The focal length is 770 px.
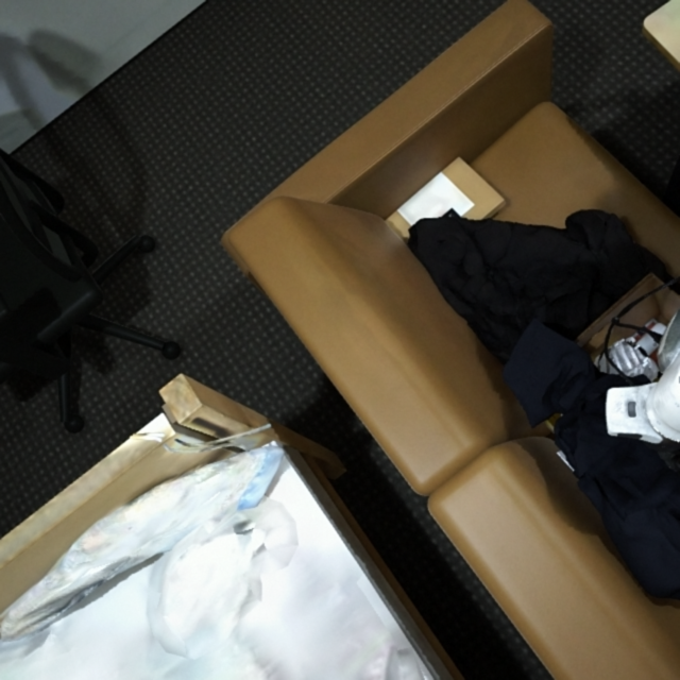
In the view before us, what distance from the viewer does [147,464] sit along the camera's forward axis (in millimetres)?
1174

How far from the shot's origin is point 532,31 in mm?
1519

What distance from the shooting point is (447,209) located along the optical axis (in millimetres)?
1683

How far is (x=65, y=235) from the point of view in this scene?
182.4 cm

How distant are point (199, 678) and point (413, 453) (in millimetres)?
585

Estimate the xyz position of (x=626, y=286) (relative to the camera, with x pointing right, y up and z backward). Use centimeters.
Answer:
(55.1, 10.3, -147.4)

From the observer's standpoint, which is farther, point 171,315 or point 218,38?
point 218,38

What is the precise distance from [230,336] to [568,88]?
4.023ft

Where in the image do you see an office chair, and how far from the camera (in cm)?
(33,257), 192.9 cm

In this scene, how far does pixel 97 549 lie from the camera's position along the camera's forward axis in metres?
1.264

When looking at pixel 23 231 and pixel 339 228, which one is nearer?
pixel 339 228

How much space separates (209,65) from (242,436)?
5.456 ft

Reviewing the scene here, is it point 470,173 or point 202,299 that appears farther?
point 202,299

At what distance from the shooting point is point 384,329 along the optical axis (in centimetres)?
127.2

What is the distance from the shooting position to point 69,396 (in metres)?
2.236

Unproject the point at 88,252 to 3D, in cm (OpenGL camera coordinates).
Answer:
(-63.8, 22.2, -194.3)

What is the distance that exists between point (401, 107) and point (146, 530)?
3.087 ft

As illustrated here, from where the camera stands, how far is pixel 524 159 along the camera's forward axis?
1.715 meters
